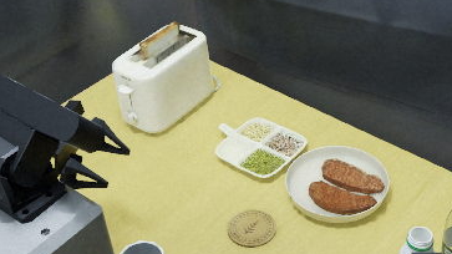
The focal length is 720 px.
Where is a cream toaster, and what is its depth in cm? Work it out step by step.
Pixel: (138, 79)
Edges: (118, 99), (210, 62)
Size in pixels = √((210 − 118)² + (99 − 62)²) = 99 px
Real size ≈ 23.5 cm
Distance = focal length × real size ÷ size in pixels = 720 × 23.5 ÷ 99 = 170.9 cm
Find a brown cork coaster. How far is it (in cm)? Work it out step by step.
Pixel: (254, 227)
Edges: (228, 228), (276, 228)
Size in pixels = 276 − 228 = 48 px
Real size ≈ 9.5 cm
Distance = focal length × real size ÷ size in pixels = 720 × 9.5 ÷ 48 = 142.5 cm
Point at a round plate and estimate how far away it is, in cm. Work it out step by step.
Pixel: (296, 173)
Edges: (285, 184), (388, 184)
Size in pixels = 388 − 285 = 103 px
Real size ≈ 20.8 cm
Distance = focal length × real size ÷ size in pixels = 720 × 20.8 ÷ 103 = 145.4 cm
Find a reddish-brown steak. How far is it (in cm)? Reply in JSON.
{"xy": [333, 204], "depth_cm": 142.5}
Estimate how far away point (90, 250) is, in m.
0.762
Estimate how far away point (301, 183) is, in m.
1.500
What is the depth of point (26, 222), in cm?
73.6
